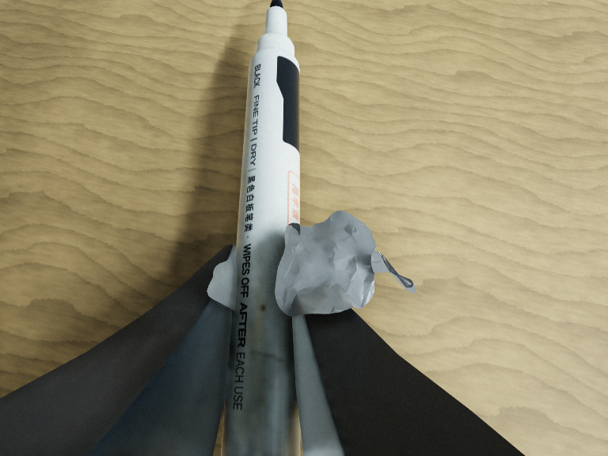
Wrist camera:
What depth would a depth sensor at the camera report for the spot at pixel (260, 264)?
7.3cm
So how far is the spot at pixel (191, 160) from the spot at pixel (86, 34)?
7.0cm
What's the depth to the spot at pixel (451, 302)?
9.6cm
